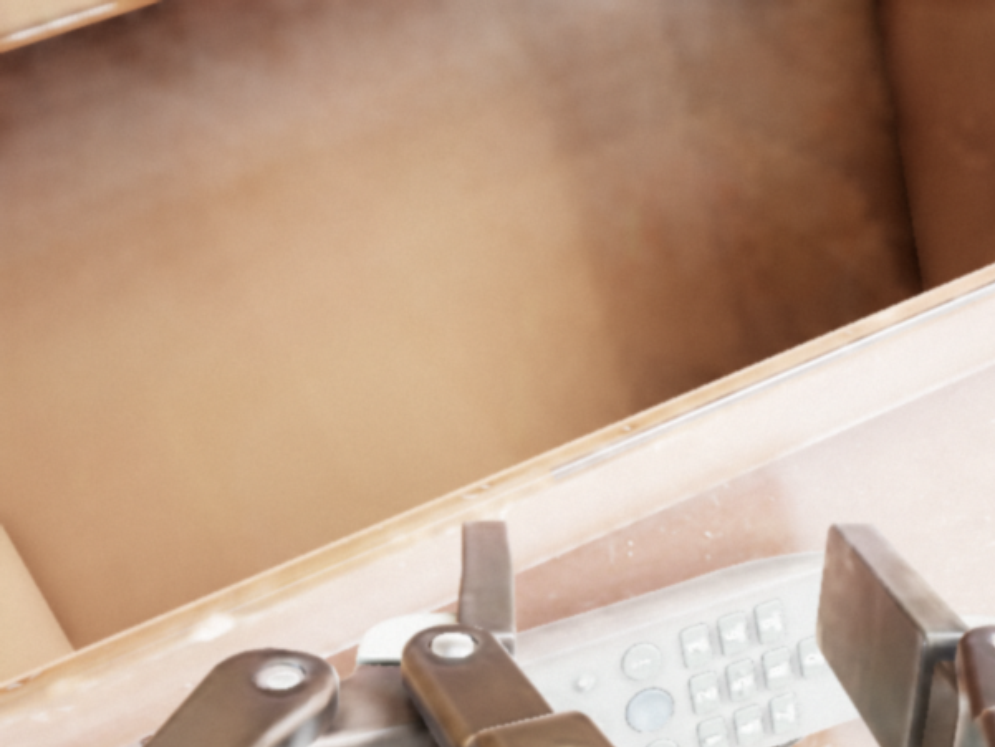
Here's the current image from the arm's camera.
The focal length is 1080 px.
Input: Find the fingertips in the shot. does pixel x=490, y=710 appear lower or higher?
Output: Lower
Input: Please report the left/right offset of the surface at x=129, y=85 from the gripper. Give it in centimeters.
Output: Left 12.7 centimeters
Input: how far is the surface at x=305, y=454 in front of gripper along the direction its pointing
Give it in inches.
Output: Around 7.6 inches
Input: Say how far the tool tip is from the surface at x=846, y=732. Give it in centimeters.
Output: Around 16.9 centimeters
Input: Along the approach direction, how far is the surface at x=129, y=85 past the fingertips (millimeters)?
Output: Around 178 millimeters
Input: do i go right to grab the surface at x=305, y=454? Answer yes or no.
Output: No
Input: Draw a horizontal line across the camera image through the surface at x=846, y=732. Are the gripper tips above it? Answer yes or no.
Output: Yes
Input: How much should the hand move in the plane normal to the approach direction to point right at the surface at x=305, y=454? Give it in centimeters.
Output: Left 8.6 centimeters, down 4.5 centimeters
